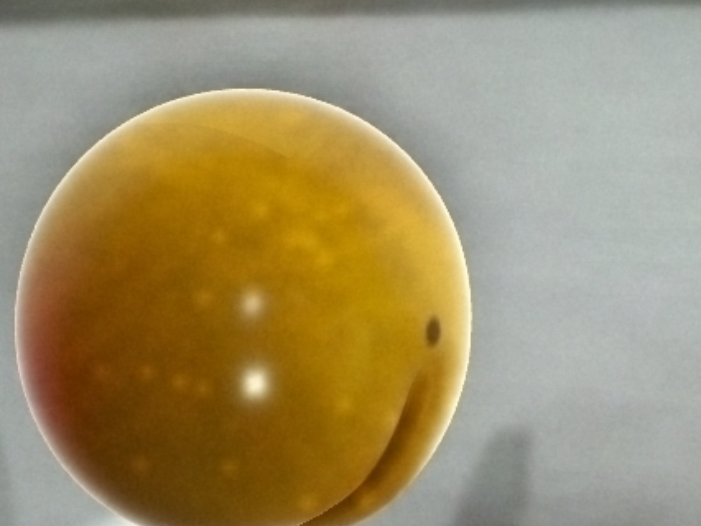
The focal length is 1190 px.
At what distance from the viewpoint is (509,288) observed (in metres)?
0.197

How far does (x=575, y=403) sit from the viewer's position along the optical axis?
21.3cm

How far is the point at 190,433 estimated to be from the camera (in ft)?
0.435

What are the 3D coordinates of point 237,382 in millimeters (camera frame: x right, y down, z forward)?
(-12, 13, 131)

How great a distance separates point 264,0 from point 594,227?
6.5 centimetres

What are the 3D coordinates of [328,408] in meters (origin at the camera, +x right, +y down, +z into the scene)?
(-0.002, 0.016, 0.134)

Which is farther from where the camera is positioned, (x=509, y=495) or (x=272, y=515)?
(x=509, y=495)

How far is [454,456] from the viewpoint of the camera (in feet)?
0.723

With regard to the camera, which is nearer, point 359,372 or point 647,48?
point 359,372

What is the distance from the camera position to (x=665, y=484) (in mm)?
226

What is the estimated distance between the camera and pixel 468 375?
209mm

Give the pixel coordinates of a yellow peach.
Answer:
[175, 285]

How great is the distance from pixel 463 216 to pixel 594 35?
36 mm

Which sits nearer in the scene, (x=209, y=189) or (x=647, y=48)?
(x=209, y=189)

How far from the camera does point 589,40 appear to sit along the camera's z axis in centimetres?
17.0

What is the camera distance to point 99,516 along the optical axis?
22.8 cm

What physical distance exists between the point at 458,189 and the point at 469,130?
0.011 meters

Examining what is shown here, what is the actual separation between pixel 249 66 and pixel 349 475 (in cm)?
6.3
